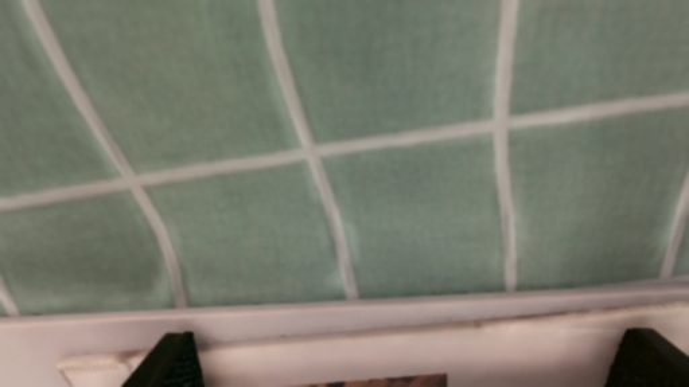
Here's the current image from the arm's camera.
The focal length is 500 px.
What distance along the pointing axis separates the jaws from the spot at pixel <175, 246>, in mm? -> 6 mm.
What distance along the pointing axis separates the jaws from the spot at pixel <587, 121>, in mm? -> 6 mm.
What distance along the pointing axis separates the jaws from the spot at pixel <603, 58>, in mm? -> 5 mm.
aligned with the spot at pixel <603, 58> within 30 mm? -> No.
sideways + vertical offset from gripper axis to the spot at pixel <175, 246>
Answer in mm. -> 52 mm to the left / 28 mm up.
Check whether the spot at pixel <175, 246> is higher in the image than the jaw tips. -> Yes.
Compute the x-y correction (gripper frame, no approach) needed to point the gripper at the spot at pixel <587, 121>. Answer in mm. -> 32 mm to the right / 58 mm up.
